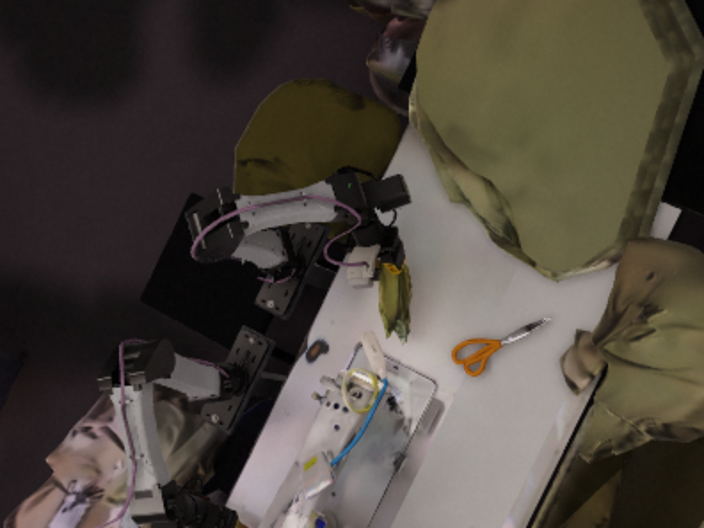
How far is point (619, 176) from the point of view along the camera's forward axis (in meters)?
2.214

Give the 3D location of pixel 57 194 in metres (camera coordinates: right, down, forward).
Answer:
(-0.878, -0.207, 3.548)

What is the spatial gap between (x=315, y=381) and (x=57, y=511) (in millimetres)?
768

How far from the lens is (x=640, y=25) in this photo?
7.364 feet

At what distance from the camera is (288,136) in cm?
269.9

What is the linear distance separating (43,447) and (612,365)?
1892 millimetres

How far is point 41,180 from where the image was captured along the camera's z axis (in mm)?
3575

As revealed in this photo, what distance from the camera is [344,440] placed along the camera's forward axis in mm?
2122

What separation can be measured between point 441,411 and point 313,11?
4.849ft

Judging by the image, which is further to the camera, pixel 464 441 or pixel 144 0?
pixel 144 0

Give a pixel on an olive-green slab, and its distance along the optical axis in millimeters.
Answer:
(559, 146), 2261 millimeters

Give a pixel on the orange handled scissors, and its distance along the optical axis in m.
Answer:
(496, 344), 2.263 m

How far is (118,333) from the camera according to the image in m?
3.406

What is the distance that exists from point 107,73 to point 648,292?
197.5 cm

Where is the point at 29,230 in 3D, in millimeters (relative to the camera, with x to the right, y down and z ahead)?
(-967, -101, 3563)

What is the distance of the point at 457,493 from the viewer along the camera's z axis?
225.8 cm

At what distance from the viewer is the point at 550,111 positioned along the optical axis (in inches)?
89.69

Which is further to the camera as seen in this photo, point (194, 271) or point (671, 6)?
point (194, 271)

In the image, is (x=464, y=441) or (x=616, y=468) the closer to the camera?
(x=464, y=441)
